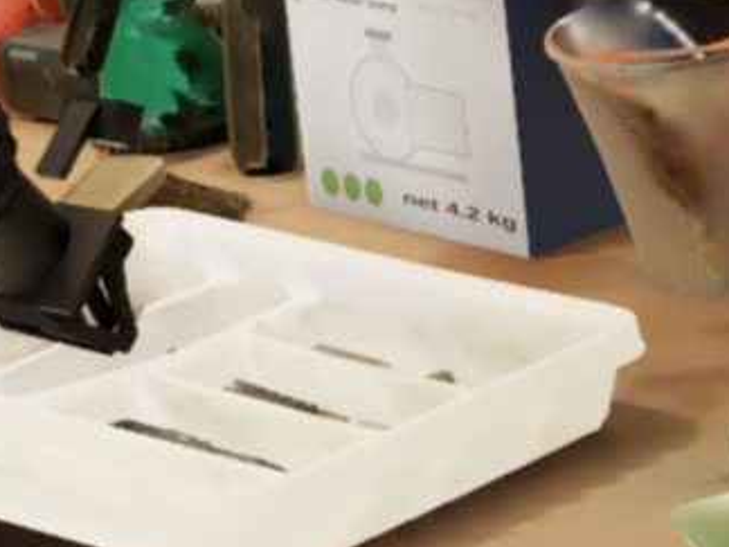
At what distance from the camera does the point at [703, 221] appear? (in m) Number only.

2.48

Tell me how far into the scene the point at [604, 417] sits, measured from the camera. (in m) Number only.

2.31

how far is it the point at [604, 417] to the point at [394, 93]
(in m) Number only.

0.41

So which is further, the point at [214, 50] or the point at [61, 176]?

point at [214, 50]

